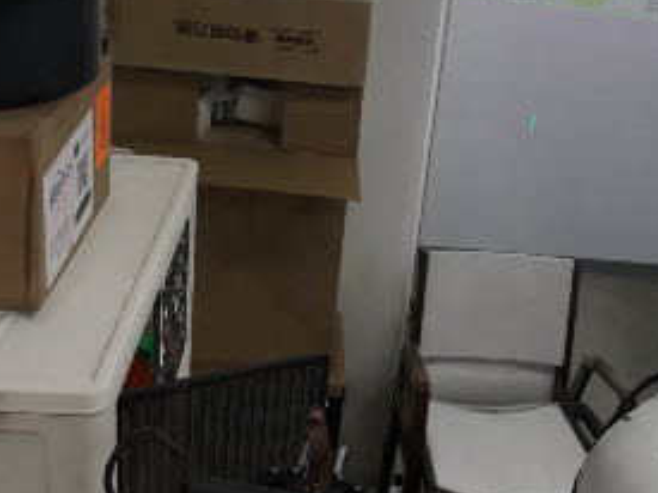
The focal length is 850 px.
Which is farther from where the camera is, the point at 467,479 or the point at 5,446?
the point at 467,479

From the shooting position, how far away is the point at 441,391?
2.45 m

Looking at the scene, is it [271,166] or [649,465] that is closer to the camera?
[649,465]

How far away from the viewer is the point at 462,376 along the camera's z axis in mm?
2448

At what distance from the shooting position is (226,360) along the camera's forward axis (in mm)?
2040

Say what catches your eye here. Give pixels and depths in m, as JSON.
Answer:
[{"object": "chair", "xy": [515, 288], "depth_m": 2.320}]

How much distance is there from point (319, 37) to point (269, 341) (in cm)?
74.5

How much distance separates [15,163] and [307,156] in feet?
3.77

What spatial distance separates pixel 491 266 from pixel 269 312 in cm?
66.1

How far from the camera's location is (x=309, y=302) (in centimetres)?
198.2

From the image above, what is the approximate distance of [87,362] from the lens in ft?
2.19

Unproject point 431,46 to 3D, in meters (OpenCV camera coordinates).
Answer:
(0.254, -0.492, 2.039)

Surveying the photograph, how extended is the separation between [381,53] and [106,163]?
4.109 ft

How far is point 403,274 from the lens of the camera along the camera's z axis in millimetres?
2328

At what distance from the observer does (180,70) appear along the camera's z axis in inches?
65.94

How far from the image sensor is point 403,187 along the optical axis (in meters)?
2.21

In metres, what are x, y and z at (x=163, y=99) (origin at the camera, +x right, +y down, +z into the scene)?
(-0.338, -0.306, 1.755)
